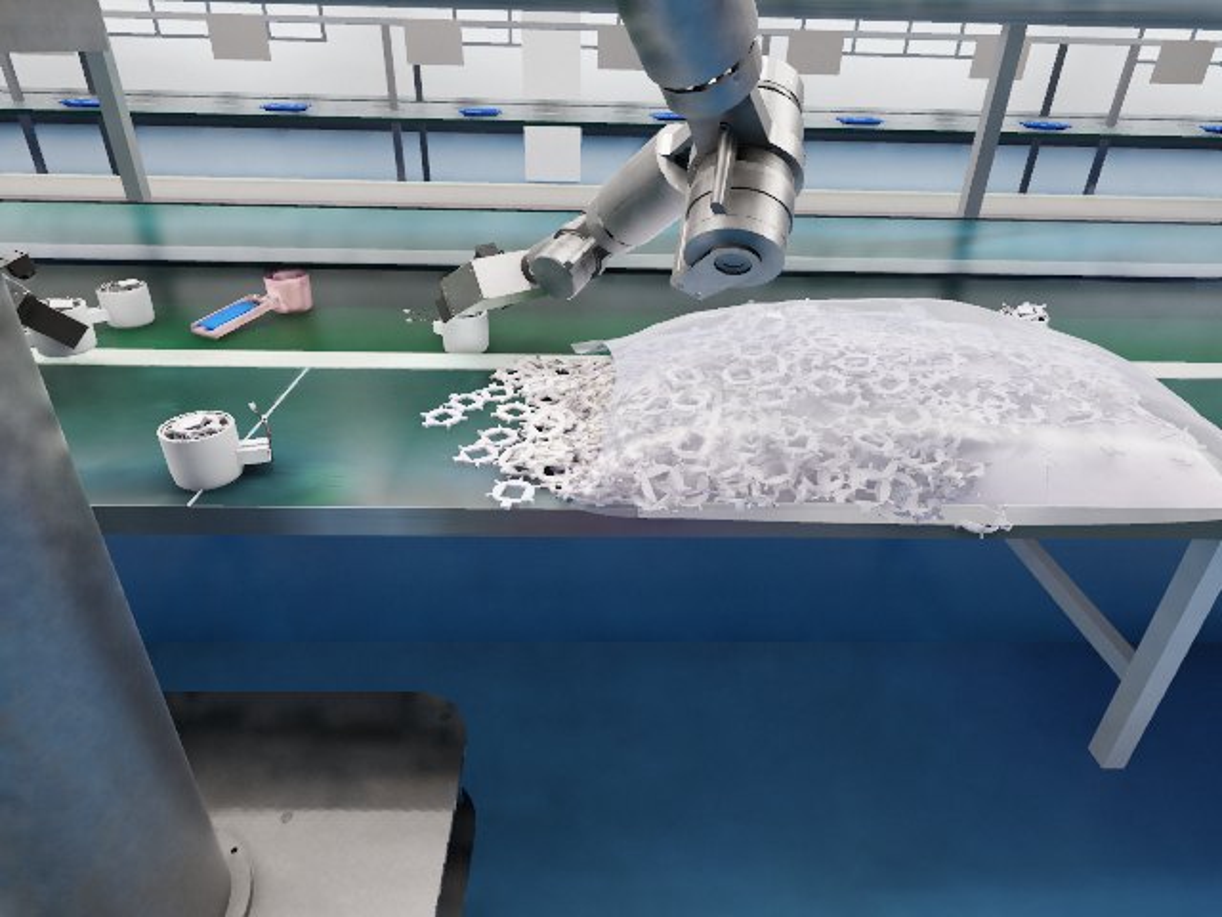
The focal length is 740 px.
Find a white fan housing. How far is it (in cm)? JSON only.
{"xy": [459, 335], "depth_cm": 97.1}
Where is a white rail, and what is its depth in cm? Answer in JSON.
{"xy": [363, 358], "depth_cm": 95.8}
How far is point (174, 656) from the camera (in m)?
1.540
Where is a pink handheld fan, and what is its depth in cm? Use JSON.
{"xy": [285, 295], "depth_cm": 110.4}
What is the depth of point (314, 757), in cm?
85.1
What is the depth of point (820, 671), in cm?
154.5
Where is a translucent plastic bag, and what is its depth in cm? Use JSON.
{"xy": [907, 388], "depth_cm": 68.7}
